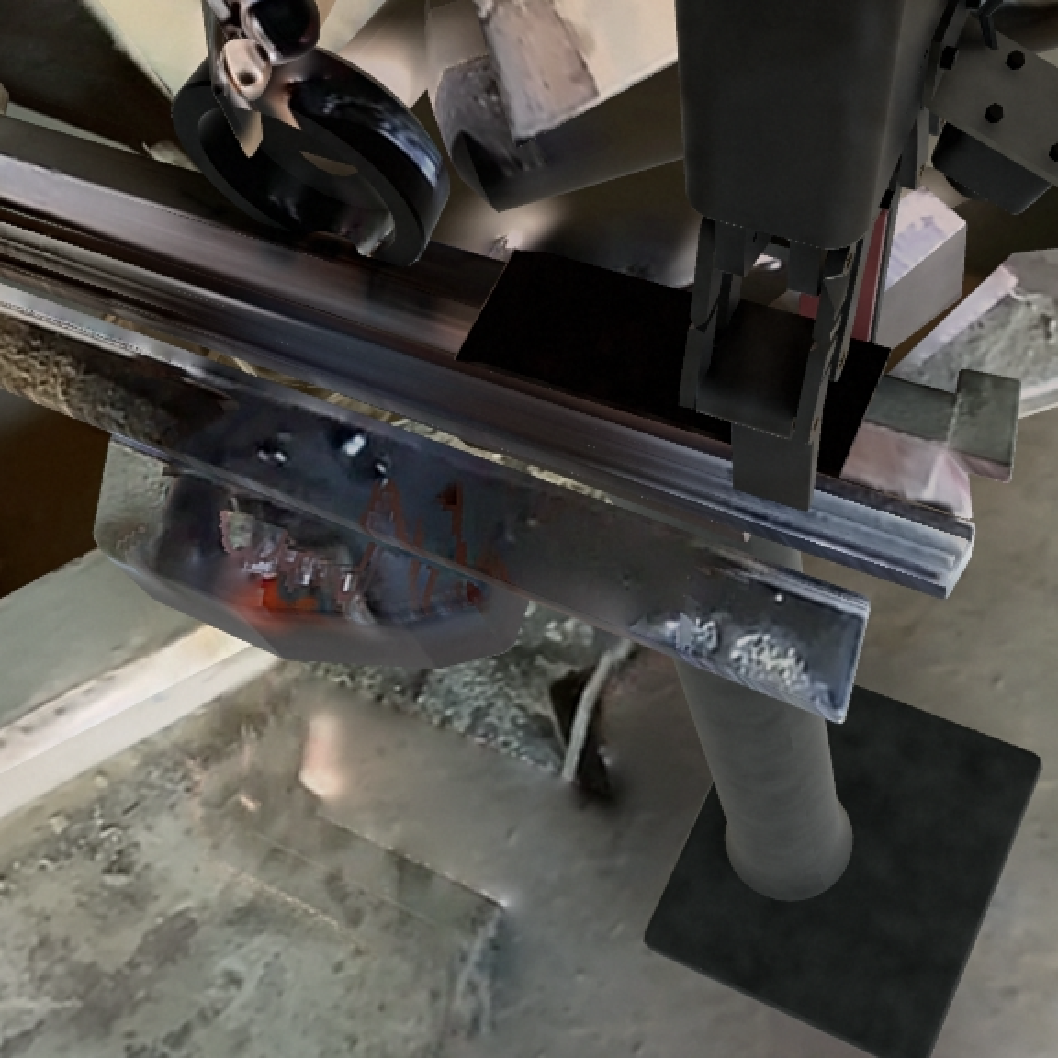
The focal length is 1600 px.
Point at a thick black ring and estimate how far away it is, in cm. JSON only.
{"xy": [329, 116], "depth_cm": 51.3}
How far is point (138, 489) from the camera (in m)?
0.66
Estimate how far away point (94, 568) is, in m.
1.69
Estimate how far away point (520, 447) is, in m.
0.56
